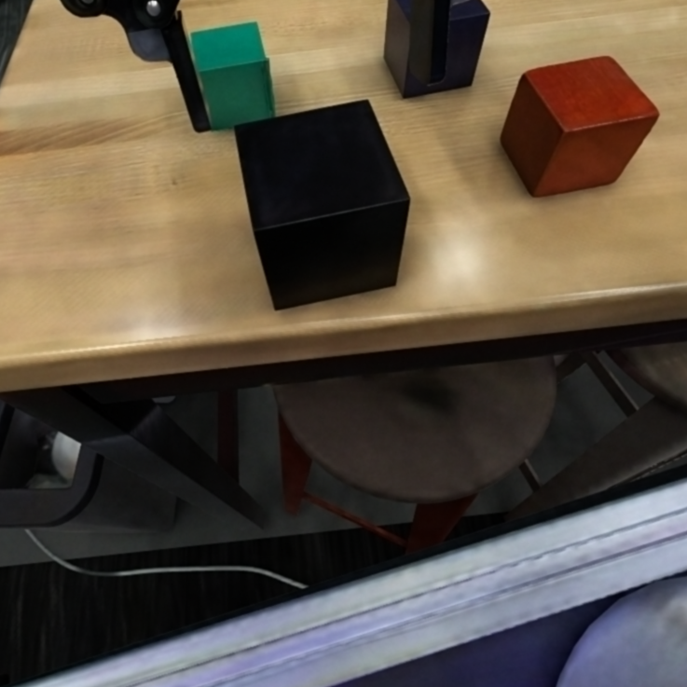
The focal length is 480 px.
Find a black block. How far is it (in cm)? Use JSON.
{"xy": [313, 253], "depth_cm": 21.5}
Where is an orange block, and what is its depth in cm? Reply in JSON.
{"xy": [550, 118], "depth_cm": 24.5}
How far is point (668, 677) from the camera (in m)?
0.126
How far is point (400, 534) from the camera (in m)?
1.080
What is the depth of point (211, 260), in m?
0.272
